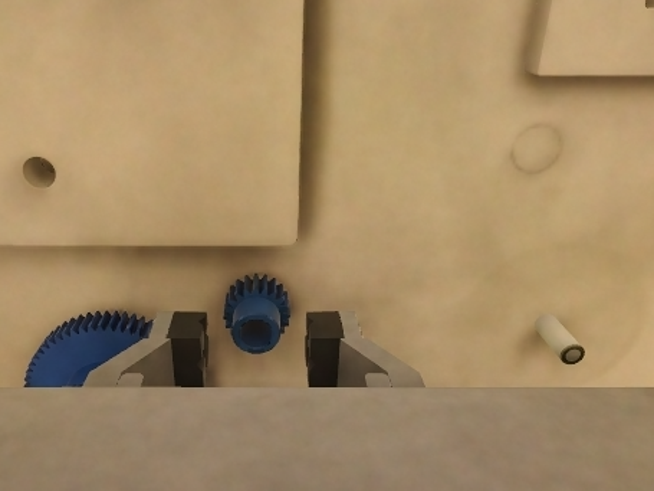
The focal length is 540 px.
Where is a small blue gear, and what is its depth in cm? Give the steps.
Pixel: (268, 318)
Endpoints: (256, 273), (256, 353)
Size in the image = 353 - 273 = 80 px
True size ≈ 2.7 cm
Distance = focal length · true size / size in the image = 540 · 2.7 / 80 = 18.2 cm
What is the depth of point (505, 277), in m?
0.184
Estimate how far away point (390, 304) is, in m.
0.189
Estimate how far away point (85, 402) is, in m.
0.110
